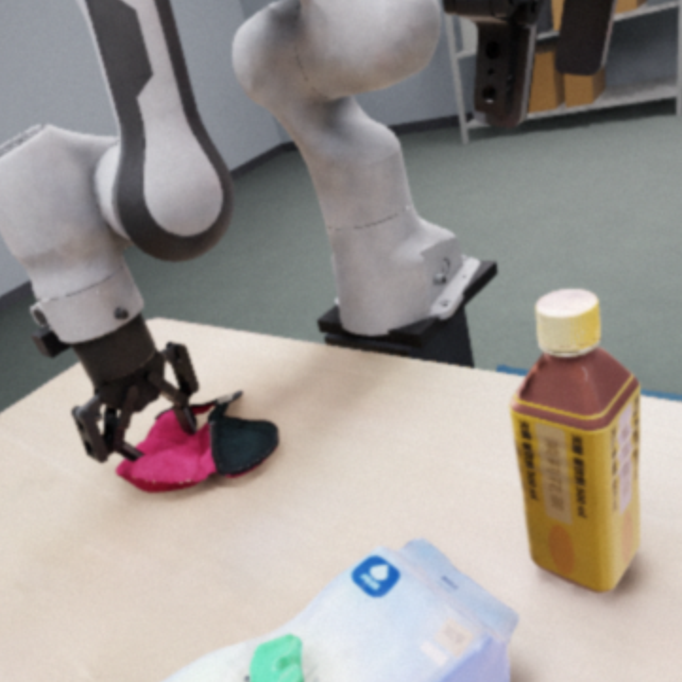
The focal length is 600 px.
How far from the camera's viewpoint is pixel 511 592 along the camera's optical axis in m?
0.428

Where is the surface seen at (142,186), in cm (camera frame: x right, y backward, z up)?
(-15.5, -45.3, 11.6)

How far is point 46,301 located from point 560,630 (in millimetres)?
486

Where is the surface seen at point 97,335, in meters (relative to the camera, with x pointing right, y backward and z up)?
(-0.229, -0.538, 0.003)

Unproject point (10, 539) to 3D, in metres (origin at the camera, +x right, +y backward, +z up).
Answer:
(-0.363, -0.612, -0.218)

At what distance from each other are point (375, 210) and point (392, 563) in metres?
0.448

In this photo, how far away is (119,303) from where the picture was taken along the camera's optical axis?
543mm

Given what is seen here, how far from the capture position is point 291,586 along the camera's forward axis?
47.4 cm

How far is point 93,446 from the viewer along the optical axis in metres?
0.571

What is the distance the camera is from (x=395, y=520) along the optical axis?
1.679 ft

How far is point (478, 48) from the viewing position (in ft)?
0.816

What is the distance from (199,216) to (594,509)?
13.72 inches

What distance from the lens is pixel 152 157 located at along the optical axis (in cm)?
45.3

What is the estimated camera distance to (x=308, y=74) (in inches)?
25.68

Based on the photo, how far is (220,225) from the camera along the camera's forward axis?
498 mm
